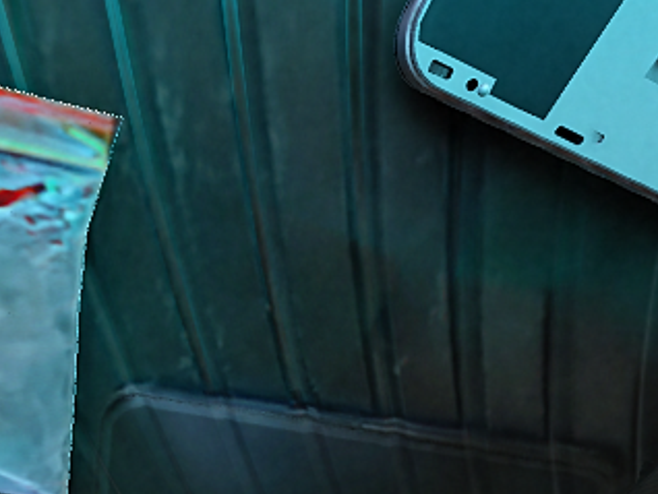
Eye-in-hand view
Pixel (454,69) sits 9.5 cm from the camera.
Relative to the camera, pixel (98,147) sits at a depth of 9.4 cm.
From where the picture was taken, the silver open phone at pixel (485,25) is about 9.4 cm away.
The image puts pixel (640,166) at a depth of 10.6 cm.
The depth at pixel (644,160) is 10.6 cm.
Pixel (501,54) lies at roughly 9.6 cm from the camera.
Pixel (507,71) appears at a camera distance of 9.7 cm.
